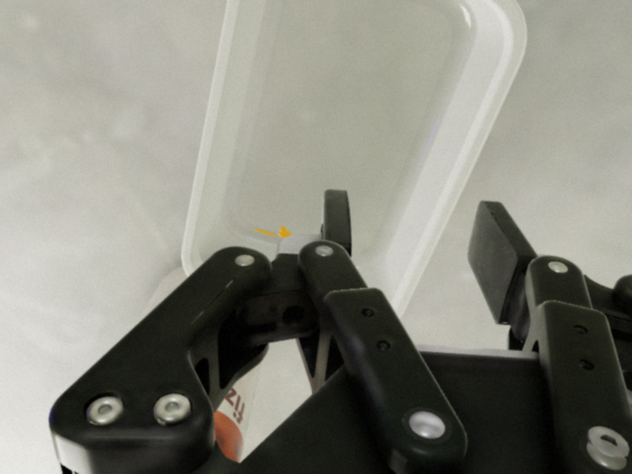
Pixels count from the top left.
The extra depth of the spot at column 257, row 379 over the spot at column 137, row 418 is 169 mm.
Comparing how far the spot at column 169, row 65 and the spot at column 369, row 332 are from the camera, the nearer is the spot at column 369, row 332.
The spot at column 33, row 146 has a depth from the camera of 261 mm.
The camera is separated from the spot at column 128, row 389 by 83 mm.
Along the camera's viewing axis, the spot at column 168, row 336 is 94 mm out.
